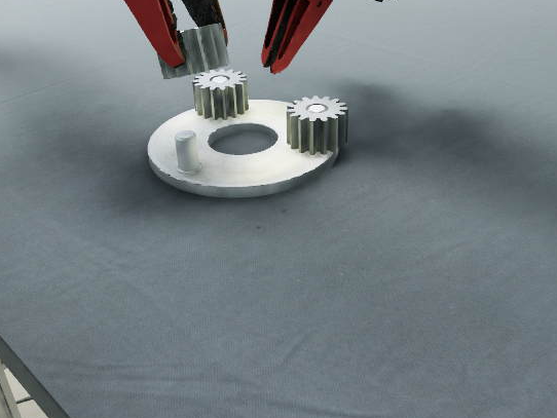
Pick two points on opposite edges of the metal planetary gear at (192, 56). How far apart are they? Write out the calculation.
Actual size ~ 2.5 cm
Opposite edges: (187, 29), (196, 72)
Size in the image = sqrt((196 - 187)**2 + (72 - 29)**2) = 44 px
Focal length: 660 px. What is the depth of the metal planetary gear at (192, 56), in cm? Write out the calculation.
Distance from the camera = focal length * actual size / size in the image = 660 * 2.5 / 44 = 37.5 cm
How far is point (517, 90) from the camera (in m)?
0.532
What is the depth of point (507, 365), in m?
0.291
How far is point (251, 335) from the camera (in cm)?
31.6
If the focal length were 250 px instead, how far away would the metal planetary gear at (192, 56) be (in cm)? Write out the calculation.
Distance from the camera = focal length * actual size / size in the image = 250 * 2.5 / 44 = 14.2 cm
